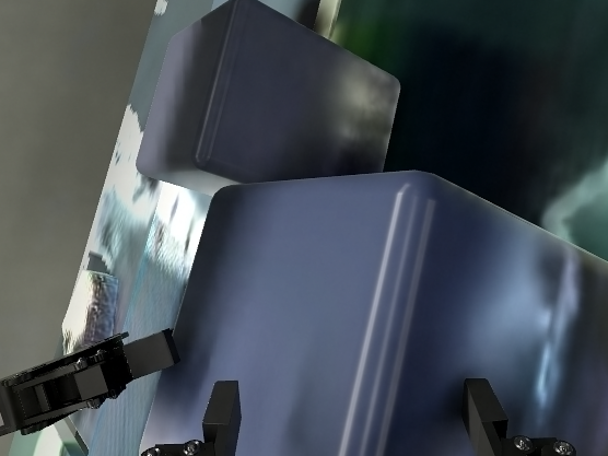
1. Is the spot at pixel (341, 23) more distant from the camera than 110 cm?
Nope.
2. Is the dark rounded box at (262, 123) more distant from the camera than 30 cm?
Yep.
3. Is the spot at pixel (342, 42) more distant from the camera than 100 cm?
Nope.
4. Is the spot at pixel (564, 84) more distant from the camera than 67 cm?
Nope.
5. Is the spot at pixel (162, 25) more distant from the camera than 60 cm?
Yep.
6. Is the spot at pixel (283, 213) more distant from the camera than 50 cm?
Nope.
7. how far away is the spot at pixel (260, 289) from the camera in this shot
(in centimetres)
22.6 cm.
